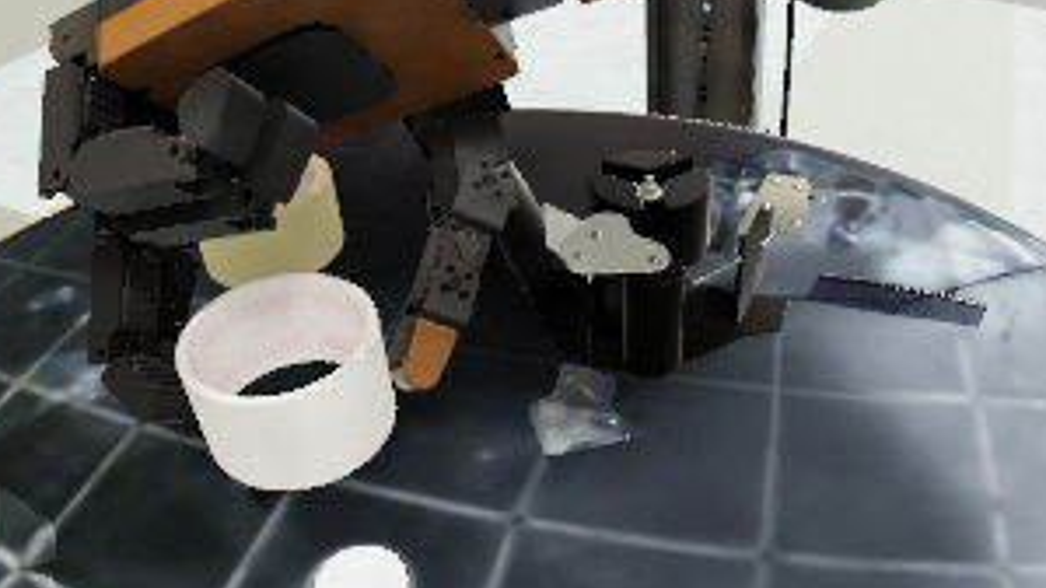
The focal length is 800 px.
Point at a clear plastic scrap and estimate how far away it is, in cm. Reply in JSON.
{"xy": [585, 393], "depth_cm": 36.2}
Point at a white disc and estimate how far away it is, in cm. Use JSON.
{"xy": [355, 579], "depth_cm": 28.6}
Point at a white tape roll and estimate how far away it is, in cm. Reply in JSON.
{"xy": [327, 320], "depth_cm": 35.2}
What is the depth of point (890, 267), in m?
0.427
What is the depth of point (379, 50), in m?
0.281
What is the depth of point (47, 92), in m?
0.251
